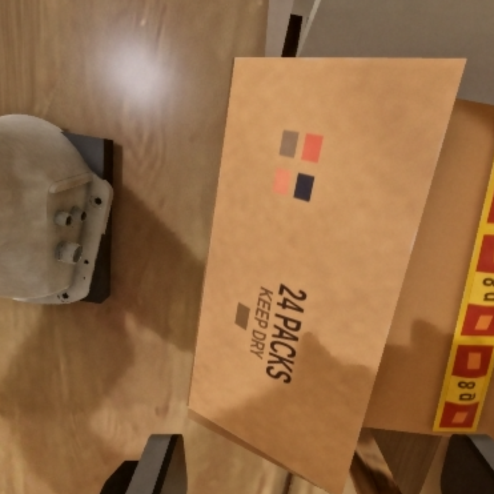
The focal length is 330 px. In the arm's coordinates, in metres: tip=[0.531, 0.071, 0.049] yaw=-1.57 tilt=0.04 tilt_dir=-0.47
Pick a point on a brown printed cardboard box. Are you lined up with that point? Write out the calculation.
Brown printed cardboard box: at (334, 336)
Going straight down, the gripper lands at: (279, 277)
Gap right in the image ~ 0.032 m
Gap up in the image ~ -0.030 m
Image right, in the arm's axes = (cos(yaw), sin(yaw)) = (cos(-1.57), sin(-1.57)) = (0.001, -1.000)
Image up, in the arm's axes = (-sin(yaw), cos(yaw)) = (1.000, 0.001)
Move = gap right * image right + gap up * image up = 0.032 * (0.001, -1.000) + (-0.030) * (1.000, 0.001) = (-0.030, -0.032) m
Target = tip + move = (0.531, 0.071) + (-0.030, -0.032) = (0.501, 0.039) m
Length of the move = sqrt((-0.030)**2 + (-0.032)**2) = 0.044 m
Lined up (within 0.02 m)? 0.044 >= 0.02, so no
